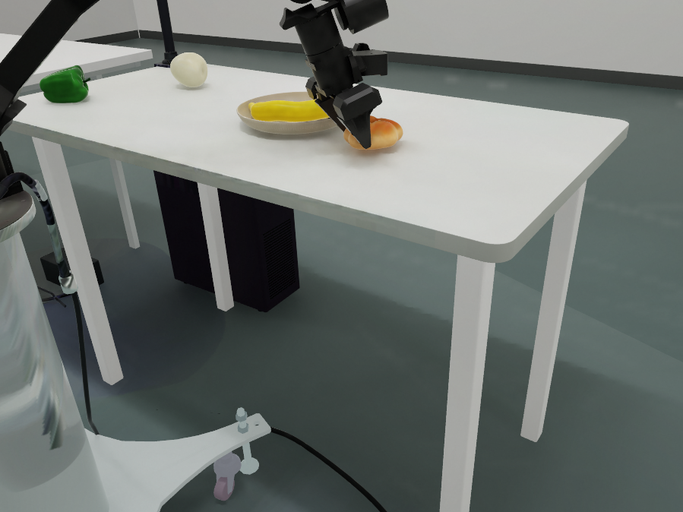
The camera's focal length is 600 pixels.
Which is the far one, the green pepper @ (58, 87) or the spot at (651, 278)?
=> spot at (651, 278)
Between the spot at (606, 267) and the pale yellow pear @ (193, 64), what's closest to the camera?
=> pale yellow pear @ (193, 64)
In this picture, how far from the camera is the spot at (4, 128)? Use feet. Roughly is fine. Number only.
=> 3
At what distance from the camera does the spot at (584, 269) appear? Use feet. Roughly is fine. Number only.
=> 7
Estimate the distance between the camera and the spot at (613, 261). Use feet. Roughly is fine. Number only.
=> 7
